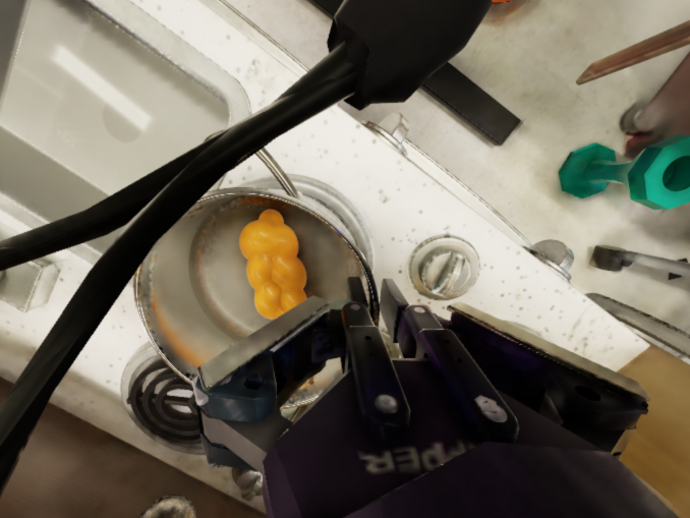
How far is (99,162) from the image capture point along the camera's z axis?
0.251m

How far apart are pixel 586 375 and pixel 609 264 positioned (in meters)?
0.905

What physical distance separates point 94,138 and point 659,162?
0.866 metres

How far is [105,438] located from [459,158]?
83.6 centimetres

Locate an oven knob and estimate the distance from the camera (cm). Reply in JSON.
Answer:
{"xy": [556, 247], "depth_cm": 26.8}

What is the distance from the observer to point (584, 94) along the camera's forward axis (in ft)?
2.253

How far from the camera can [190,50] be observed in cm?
16.7

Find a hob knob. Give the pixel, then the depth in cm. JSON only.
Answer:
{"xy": [447, 273], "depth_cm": 20.4}

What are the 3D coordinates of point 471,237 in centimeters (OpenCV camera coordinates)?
(9.3, -1.7, 21.3)

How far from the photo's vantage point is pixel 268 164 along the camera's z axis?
0.410 feet

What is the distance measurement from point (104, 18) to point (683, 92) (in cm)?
102.8

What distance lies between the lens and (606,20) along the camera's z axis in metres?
0.639

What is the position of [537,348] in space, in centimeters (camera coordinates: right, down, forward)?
(6.5, 3.0, 10.1)

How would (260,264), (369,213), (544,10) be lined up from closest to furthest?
(260,264), (369,213), (544,10)

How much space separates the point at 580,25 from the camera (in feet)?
2.102

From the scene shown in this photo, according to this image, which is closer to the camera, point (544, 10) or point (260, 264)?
point (260, 264)

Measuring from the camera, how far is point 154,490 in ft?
0.883

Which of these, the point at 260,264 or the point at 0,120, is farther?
the point at 0,120

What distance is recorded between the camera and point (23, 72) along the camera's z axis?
0.224m
